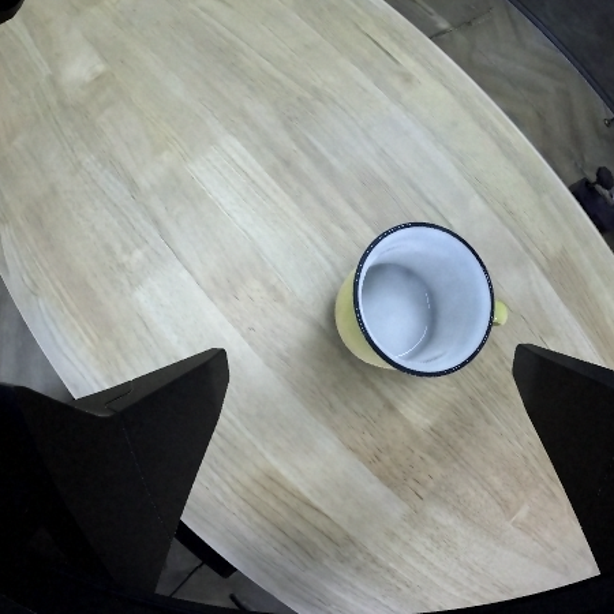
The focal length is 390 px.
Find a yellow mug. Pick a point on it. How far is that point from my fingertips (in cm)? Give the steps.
Where the fingertips would meet: pixel (373, 366), depth ≈ 11.1 cm
Yellow mug: pixel (396, 319), depth ≈ 30.4 cm
Ahead = object depth - fingertip depth = 30.4 - 11.1 = 19.3 cm
Right of the fingertips ≈ 2.6 cm
Down from the fingertips ≈ 0.3 cm
Distance = √(ahead² + right² + down²) = √(19.3² + 2.6² + 0.3²) = 19.5 cm
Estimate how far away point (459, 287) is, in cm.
27.1
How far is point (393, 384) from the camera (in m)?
0.305
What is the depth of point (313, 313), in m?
0.299
